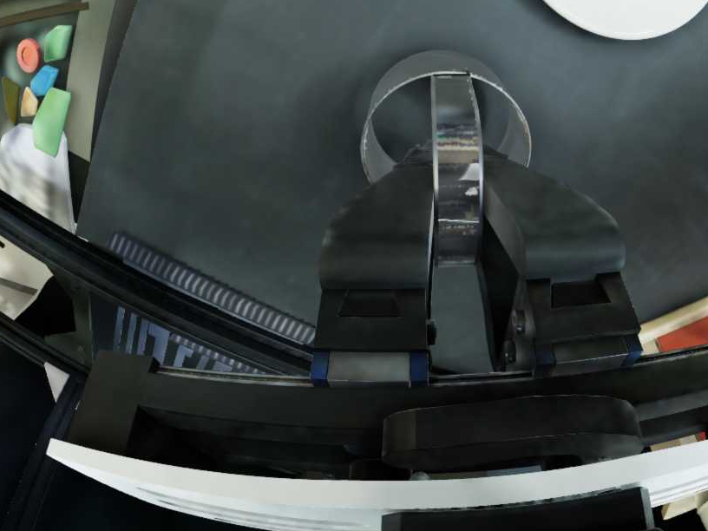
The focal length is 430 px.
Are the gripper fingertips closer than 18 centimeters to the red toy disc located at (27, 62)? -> no
